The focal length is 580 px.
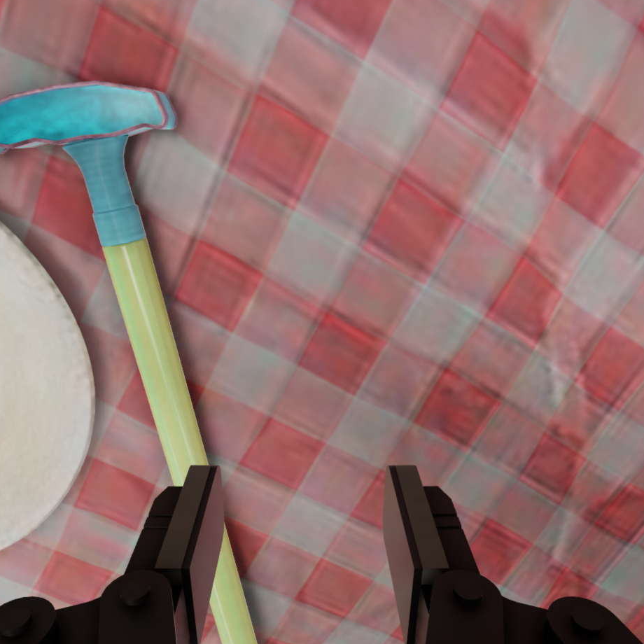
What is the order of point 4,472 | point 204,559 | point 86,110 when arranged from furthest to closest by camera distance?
point 4,472 → point 86,110 → point 204,559

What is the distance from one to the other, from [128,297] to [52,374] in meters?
0.054

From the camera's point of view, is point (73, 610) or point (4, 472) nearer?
point (73, 610)

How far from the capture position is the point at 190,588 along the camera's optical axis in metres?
0.107

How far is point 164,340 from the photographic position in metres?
0.241

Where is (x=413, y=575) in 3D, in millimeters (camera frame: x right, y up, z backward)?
(17, -48, -107)

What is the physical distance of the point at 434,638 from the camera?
0.296 feet

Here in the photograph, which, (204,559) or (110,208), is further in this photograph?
(110,208)

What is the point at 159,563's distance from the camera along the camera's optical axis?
10.6 centimetres

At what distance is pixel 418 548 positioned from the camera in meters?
0.111

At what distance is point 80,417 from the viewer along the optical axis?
0.251m

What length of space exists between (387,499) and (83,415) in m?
0.164

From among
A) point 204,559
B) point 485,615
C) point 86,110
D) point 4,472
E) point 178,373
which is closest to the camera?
point 485,615

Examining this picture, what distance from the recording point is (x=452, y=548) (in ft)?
0.384

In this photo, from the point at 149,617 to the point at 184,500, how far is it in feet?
0.107

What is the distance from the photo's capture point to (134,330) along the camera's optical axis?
0.236 metres

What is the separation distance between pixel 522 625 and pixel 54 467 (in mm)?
225

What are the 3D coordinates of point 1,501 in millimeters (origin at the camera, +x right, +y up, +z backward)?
(-154, -86, -270)

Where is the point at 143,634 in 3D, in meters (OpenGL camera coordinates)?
(-0.029, -0.051, -0.090)

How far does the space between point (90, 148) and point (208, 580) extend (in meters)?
0.162

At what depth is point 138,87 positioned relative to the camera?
209 mm

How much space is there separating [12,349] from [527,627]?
236 millimetres

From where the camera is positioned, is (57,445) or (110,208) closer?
(110,208)
